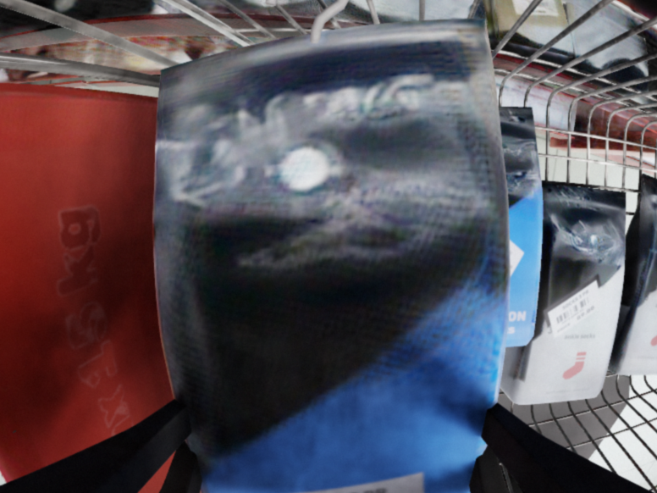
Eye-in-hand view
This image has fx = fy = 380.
Now find how far the spot at (616, 105) is from the spot at (595, 288). In millimeters, please. about 202 mm
Tell me which of the spot at (616, 105) and the spot at (418, 269) sits nearer to the lens. the spot at (418, 269)
Which is the far one, the spot at (124, 292) or the spot at (371, 396)? the spot at (124, 292)
In this image, is the spot at (595, 288) over 500 mm away from the camera? no
Need the farther of the spot at (626, 287) and the spot at (494, 197) from the camera. the spot at (626, 287)
So how far is the spot at (124, 292) from the spot at (418, 269) (millimeters)? about 128 mm
Now find how far the spot at (494, 197) is from the spot at (371, 396). In millimeters, please. about 56 mm
